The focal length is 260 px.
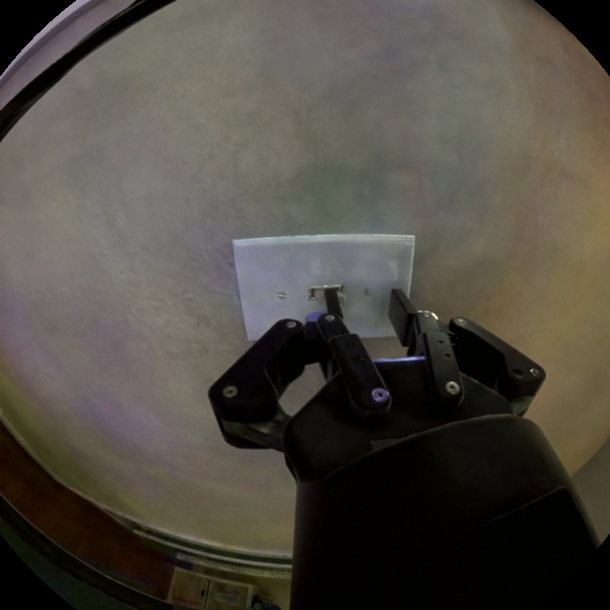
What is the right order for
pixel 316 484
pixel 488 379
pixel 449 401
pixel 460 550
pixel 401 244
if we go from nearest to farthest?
pixel 460 550 → pixel 316 484 → pixel 449 401 → pixel 488 379 → pixel 401 244

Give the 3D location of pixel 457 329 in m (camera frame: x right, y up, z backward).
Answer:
(0.075, -0.012, -0.114)

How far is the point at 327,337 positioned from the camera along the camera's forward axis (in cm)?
11.1

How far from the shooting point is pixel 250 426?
3.09 inches

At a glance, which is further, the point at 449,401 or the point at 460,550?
the point at 449,401

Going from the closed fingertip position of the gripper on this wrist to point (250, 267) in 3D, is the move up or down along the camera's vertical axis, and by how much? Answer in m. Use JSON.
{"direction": "up", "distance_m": 0.024}

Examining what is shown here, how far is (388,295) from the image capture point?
0.594 ft

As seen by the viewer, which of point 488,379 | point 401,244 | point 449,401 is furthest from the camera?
point 401,244

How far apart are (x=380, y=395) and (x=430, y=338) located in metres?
0.040

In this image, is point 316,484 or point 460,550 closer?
point 460,550

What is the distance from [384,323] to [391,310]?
1.12 inches

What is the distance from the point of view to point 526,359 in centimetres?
8.5

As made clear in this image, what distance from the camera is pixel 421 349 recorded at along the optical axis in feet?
0.336

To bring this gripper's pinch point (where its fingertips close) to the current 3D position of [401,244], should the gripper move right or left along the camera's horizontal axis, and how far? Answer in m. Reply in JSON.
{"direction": "right", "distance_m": 0.026}

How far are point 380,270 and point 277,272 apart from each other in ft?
0.231

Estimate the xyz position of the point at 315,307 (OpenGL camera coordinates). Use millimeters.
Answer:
(8, -2, -188)

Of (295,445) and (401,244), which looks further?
(401,244)

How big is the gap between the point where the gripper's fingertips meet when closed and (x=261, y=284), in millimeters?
70

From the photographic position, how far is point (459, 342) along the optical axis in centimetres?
11.6

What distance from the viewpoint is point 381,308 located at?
186mm

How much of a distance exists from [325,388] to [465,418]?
4.9 cm

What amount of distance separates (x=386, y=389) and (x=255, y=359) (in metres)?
0.050

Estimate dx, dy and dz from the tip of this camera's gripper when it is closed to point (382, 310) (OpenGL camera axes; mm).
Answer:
(18, -6, -15)

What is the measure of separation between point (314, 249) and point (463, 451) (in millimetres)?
149

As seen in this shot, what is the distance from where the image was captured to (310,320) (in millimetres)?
135

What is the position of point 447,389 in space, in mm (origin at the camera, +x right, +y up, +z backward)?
(45, -27, -72)

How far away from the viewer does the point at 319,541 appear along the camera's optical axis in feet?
0.110
